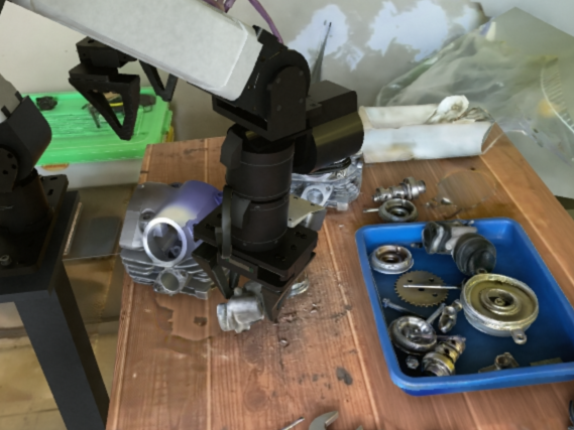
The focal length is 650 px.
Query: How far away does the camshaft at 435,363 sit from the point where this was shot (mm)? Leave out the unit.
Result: 583
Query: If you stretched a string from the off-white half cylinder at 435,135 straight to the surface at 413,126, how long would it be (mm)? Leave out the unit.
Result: 34
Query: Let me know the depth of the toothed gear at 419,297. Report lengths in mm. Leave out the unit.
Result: 687
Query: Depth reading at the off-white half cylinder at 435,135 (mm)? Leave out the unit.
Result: 907
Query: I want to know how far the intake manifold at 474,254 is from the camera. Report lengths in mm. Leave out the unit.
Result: 691
